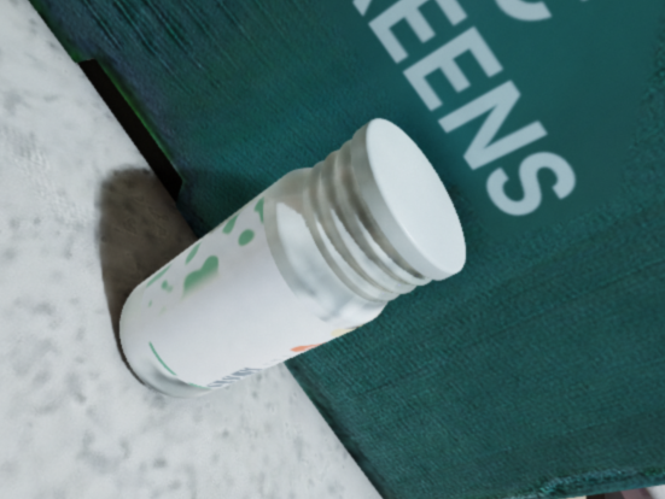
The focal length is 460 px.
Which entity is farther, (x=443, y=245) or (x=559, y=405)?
(x=559, y=405)

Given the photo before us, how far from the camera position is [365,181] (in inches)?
3.65

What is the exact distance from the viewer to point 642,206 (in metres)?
0.122

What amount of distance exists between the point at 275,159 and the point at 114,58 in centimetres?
7.4

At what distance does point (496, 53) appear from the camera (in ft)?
0.393

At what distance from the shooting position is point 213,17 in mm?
147

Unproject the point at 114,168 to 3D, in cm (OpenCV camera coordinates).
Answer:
(-8.2, -3.0, 17.1)

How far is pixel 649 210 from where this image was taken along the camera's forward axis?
0.398 feet

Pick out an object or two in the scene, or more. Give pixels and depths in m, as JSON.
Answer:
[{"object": "small spice jar", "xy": [281, 303], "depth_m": 0.107}]

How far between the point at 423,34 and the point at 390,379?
0.392ft

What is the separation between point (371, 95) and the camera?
0.137 m

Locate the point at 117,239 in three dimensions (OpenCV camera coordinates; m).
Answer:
(-0.075, -0.004, 0.159)

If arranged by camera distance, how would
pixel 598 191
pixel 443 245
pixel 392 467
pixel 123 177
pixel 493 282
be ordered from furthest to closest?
pixel 392 467 → pixel 123 177 → pixel 493 282 → pixel 598 191 → pixel 443 245

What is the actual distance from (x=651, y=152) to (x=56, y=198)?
173 millimetres

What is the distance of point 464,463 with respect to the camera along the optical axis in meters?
0.179

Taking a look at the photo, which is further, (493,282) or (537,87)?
(493,282)

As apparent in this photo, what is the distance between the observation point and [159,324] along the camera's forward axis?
12.8 centimetres

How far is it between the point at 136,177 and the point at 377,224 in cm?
12.1
